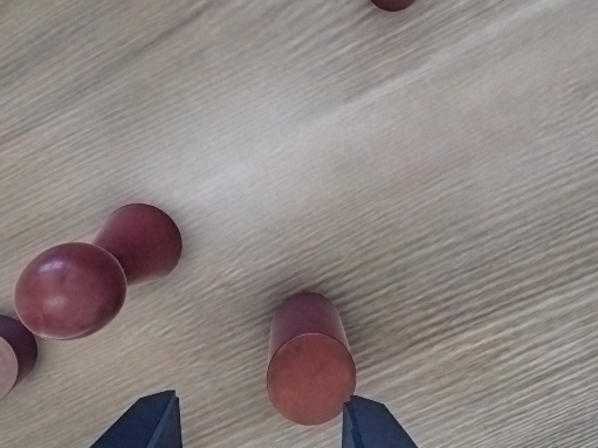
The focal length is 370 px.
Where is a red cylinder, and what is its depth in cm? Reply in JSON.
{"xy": [302, 344], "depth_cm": 14.2}
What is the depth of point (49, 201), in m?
0.170
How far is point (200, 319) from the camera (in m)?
0.183
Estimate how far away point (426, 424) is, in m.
0.197
